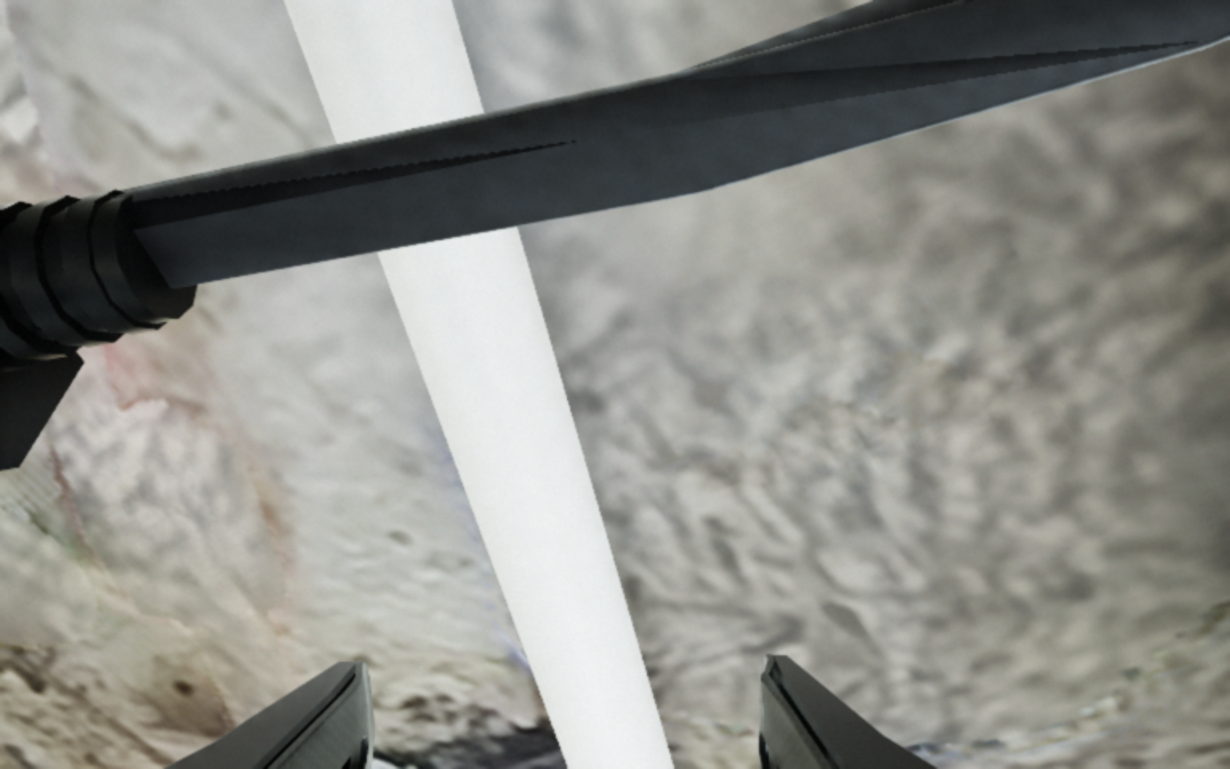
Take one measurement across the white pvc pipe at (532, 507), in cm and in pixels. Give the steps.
Real size ≈ 2.9 cm
Endpoints: (477, 524), (594, 490)
Apparent size = √((594 - 477)² + (524 - 490)²) = 122 px
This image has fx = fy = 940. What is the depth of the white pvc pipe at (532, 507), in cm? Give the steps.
Distance from the camera = focal length × real size / apparent size = 940 × 2.9 / 122 = 22.3 cm
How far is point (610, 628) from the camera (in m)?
0.236
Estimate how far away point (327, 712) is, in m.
0.118
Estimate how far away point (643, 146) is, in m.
0.038
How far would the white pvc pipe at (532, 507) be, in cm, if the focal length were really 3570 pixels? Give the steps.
Distance from the camera = focal length × real size / apparent size = 3570 × 2.9 / 122 = 84.9 cm
